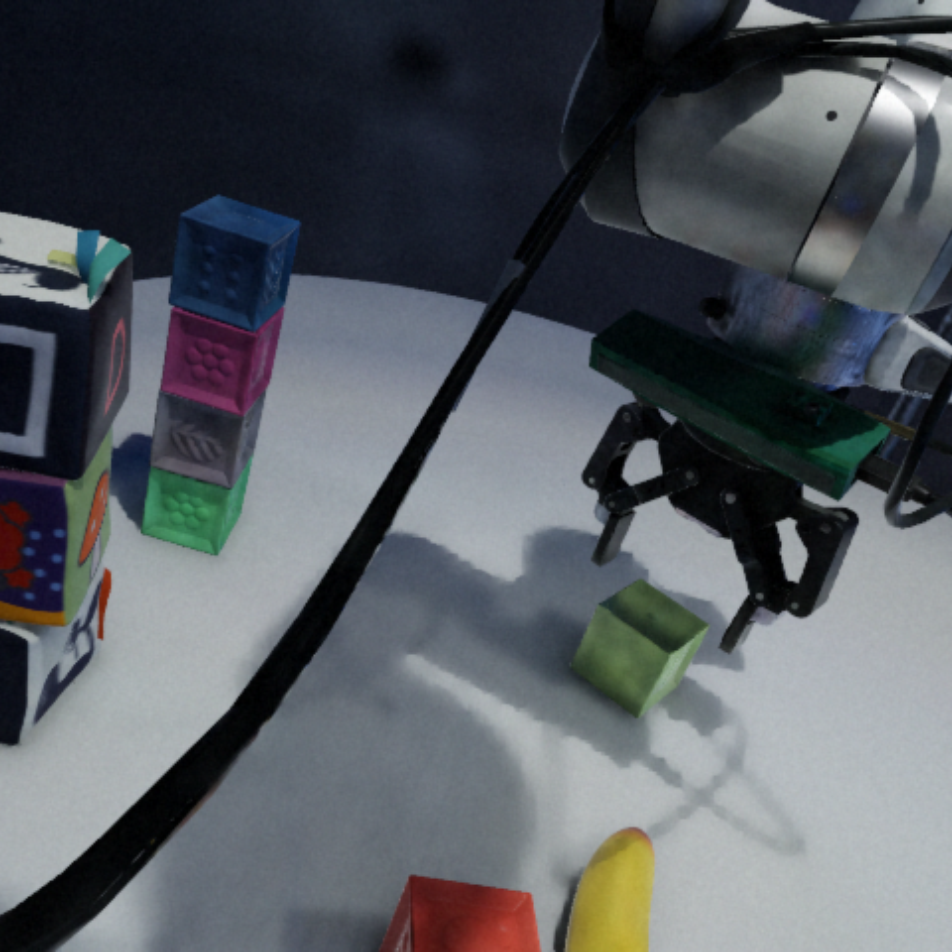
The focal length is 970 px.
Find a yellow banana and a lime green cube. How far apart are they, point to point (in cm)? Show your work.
Yellow banana: at (597, 913), depth ~ 42.7 cm
Lime green cube: at (633, 623), depth ~ 59.0 cm
Difference in the image plane ~ 11.8 cm
Depth difference = 59.0 - 42.7 = 16.3 cm
Total distance = sqrt(difference in the image plane**2 + depth difference**2) = sqrt(11.8**2 + 16.3**2) = 20.1 cm
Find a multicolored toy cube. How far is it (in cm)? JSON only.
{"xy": [34, 550], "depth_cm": 40.7}
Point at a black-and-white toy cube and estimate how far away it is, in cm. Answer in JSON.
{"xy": [46, 338], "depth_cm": 35.7}
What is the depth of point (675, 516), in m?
0.833
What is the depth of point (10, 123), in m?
1.353
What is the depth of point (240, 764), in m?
0.492
